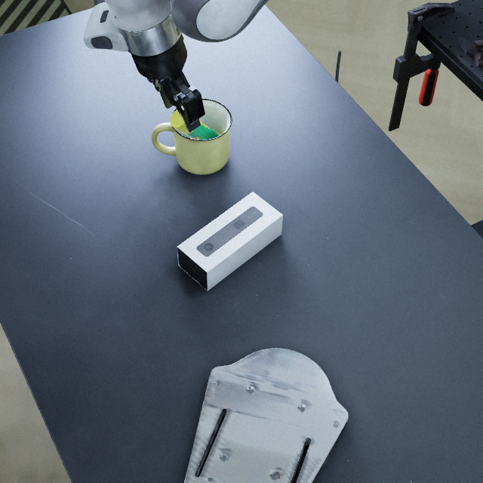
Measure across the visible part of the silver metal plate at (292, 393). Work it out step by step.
Real size ~ 18.9 cm
Edge pixels: (200, 415), (348, 415)
Size in the image = 348 - 200 = 148 px
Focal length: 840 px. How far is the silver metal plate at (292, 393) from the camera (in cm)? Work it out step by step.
Distance from the camera = focal length * real size / size in the image = 840 * 18.9 / 148 = 107.3 cm
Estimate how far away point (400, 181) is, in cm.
135.6
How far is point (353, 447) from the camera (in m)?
1.067
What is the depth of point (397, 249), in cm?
126.9
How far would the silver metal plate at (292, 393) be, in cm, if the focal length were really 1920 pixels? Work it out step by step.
Distance from the camera = focal length * real size / size in the image = 1920 * 18.9 / 148 = 245.2 cm
